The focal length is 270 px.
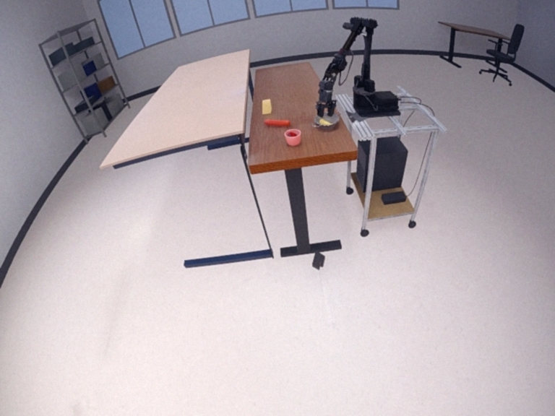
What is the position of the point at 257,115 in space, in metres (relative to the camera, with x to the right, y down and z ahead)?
(-0.093, -0.434, 1.189)

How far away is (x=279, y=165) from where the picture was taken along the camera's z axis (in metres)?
0.921

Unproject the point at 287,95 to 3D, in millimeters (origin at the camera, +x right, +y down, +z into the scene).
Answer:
(51, -588, 1305)

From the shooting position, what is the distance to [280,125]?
1068 millimetres

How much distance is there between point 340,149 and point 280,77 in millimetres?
903

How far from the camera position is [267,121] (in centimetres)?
108.3

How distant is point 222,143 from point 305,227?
1449 mm

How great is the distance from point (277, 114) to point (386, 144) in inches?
25.15

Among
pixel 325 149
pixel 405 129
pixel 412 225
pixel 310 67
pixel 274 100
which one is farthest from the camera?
pixel 310 67

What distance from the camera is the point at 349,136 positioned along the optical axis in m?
0.958

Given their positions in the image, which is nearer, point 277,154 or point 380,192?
point 277,154

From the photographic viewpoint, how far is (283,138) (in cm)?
100.8

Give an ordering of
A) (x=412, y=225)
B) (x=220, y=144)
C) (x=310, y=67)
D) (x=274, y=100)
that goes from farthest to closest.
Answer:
(x=220, y=144) → (x=310, y=67) → (x=412, y=225) → (x=274, y=100)

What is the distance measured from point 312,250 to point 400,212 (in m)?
0.536

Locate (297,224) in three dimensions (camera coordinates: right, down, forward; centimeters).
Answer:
(9.6, 7.9, 128.6)

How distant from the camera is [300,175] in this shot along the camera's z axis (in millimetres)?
1069

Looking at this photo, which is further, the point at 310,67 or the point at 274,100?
the point at 310,67

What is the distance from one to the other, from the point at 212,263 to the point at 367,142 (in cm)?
112.1

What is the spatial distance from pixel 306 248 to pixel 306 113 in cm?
71.6

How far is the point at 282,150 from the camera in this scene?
95.0cm

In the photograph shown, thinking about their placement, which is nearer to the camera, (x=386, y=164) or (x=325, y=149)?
(x=325, y=149)

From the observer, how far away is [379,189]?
1.483m

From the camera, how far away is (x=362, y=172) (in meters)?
1.440
